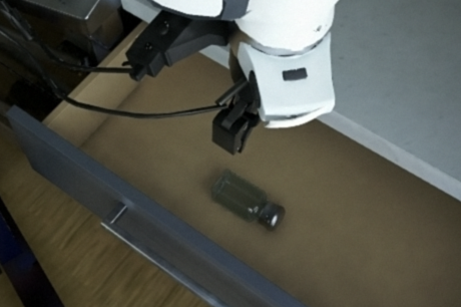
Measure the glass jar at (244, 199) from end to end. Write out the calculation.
Actual size ≈ 7.2 cm
Endpoints: (215, 181), (262, 210)
Size in the image = √((262 − 215)² + (210 − 181)²) = 55 px
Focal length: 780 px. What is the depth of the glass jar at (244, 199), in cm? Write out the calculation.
Depth = focal length × actual size ÷ size in the image = 780 × 7.2 ÷ 55 = 102.1 cm
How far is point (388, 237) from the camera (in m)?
1.01
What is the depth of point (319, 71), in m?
0.65
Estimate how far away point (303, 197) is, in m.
1.05
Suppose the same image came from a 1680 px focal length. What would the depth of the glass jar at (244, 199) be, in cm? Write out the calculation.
Depth = focal length × actual size ÷ size in the image = 1680 × 7.2 ÷ 55 = 219.9 cm
